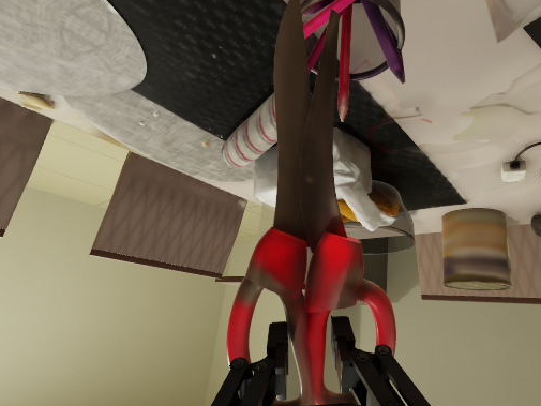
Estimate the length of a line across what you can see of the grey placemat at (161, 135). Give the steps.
Actual size: about 35.4 cm
Opposite edges: (89, 96), (245, 182)
Size in the image = sqrt((245 - 89)^2 + (182 - 96)^2) = 178 px
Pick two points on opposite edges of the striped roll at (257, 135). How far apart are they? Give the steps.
Actual size: about 5.5 cm
Opposite edges: (244, 122), (269, 147)
Size in the image = sqrt((269 - 244)^2 + (147 - 122)^2) = 35 px
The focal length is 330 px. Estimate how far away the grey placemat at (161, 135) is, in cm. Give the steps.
Depth = focal length * actual size / size in the image = 330 * 35.4 / 178 = 65.6 cm
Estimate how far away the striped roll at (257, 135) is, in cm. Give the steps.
Depth = focal length * actual size / size in the image = 330 * 5.5 / 35 = 51.9 cm
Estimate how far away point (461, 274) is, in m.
0.823
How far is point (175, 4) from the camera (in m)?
0.362
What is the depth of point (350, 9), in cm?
30.5
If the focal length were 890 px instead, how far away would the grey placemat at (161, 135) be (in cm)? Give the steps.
Depth = focal length * actual size / size in the image = 890 * 35.4 / 178 = 177.0 cm
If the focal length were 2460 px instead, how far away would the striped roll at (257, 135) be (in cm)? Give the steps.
Depth = focal length * actual size / size in the image = 2460 * 5.5 / 35 = 386.6 cm
